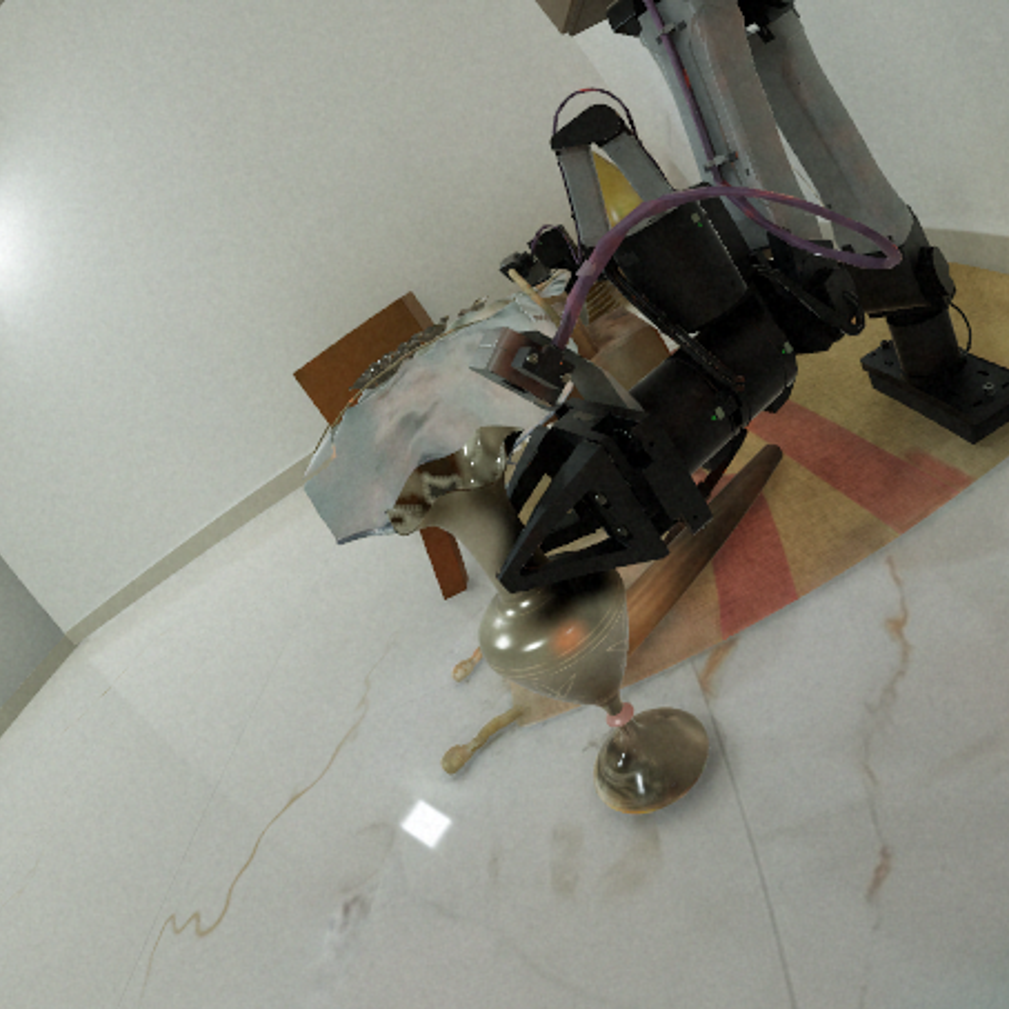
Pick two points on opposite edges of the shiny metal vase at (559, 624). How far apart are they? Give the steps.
Physical size ≈ 8.2 cm
Edges: (493, 669), (624, 582)
Apparent size = √((624 - 493)² + (669 - 582)²) = 157 px
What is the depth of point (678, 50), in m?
0.297
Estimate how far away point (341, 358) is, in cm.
179.4
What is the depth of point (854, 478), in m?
0.487
